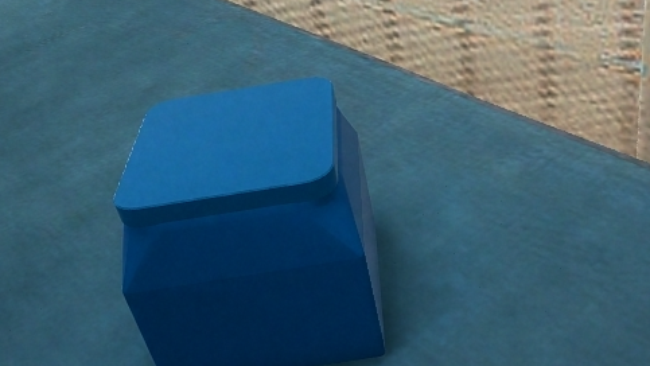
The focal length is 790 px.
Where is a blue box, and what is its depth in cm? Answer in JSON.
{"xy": [203, 246], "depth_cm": 19.8}
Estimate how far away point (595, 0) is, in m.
0.491
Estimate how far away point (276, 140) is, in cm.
20.9
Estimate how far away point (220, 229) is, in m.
0.196
